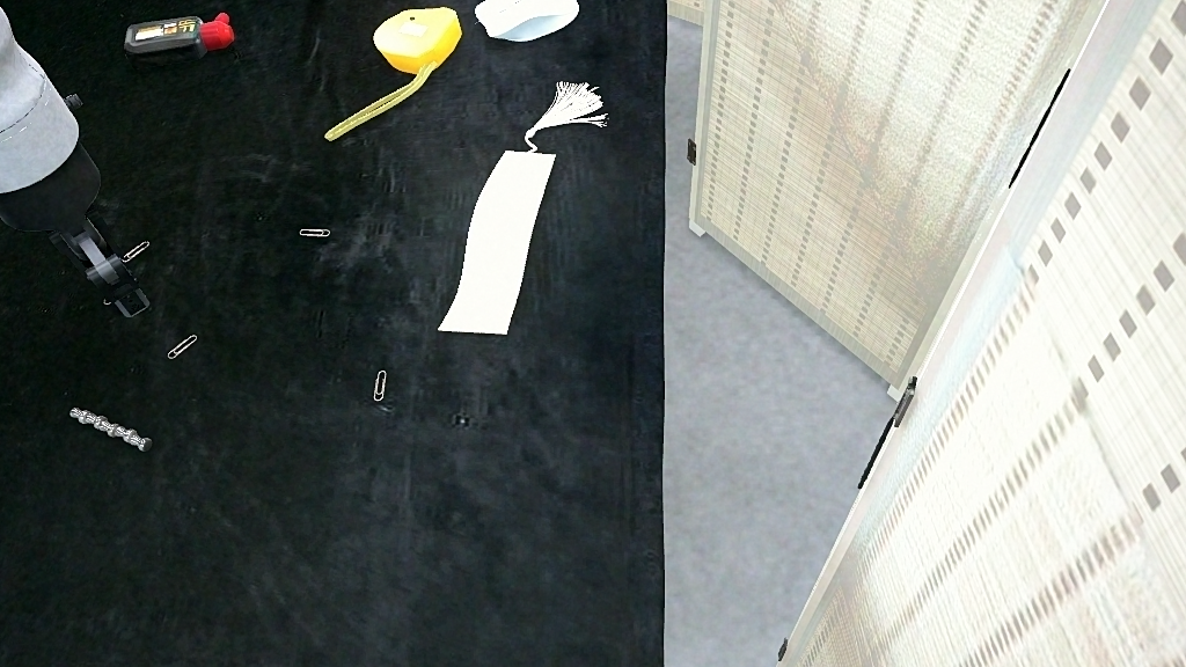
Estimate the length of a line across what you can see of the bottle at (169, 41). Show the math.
Physical size ≈ 7.9 cm
Edges: (123, 48), (201, 37)
Size in pixels = √((201 − 123)² + (48 − 37)²) = 79 px
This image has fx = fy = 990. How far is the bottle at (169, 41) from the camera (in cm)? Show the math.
Depth = focal length × physical size / size in pixels = 990 × 7.9 / 79 = 99.0 cm
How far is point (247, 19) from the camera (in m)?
1.092
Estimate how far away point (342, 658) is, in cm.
68.6
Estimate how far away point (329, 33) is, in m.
1.071
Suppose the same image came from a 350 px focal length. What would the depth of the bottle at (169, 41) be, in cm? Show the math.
Depth = focal length × physical size / size in pixels = 350 × 7.9 / 79 = 35.0 cm
